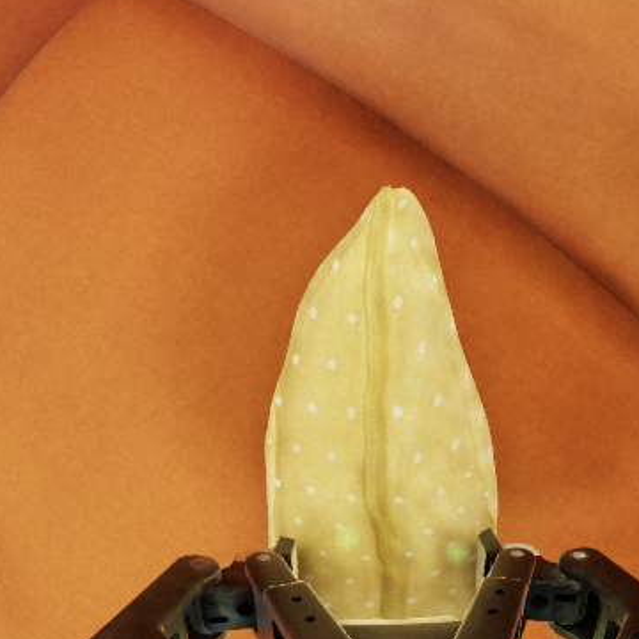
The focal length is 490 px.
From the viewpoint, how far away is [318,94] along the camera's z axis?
0.781 feet

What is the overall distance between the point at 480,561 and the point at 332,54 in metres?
0.214

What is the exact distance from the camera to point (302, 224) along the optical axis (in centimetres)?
21.1

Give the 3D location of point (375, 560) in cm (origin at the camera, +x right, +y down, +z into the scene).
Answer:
(1.7, 7.7, 14.2)

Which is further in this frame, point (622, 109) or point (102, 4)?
point (102, 4)

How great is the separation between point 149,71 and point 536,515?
292mm

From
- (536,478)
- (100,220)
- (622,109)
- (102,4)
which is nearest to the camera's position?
(622,109)

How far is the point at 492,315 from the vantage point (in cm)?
20.4

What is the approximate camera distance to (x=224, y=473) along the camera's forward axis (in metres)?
0.197

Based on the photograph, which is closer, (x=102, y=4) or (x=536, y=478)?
(x=536, y=478)

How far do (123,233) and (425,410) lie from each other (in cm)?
15.9

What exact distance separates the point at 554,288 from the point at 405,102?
11.4 cm

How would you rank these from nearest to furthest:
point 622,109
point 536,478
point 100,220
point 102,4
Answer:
point 622,109 → point 536,478 → point 100,220 → point 102,4

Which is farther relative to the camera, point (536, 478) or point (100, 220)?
point (100, 220)

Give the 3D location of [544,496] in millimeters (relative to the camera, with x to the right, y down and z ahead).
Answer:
(98, 79, 191)

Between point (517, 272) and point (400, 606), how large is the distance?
0.154m

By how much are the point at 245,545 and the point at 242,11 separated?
25.7 cm

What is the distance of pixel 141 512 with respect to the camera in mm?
197

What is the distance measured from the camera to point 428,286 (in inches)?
5.37

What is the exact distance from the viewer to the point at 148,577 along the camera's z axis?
0.633ft

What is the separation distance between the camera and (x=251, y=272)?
0.208 meters

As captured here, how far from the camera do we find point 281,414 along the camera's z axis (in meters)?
0.152

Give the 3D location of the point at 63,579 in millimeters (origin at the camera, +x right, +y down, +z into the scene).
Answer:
(-128, 126, 194)
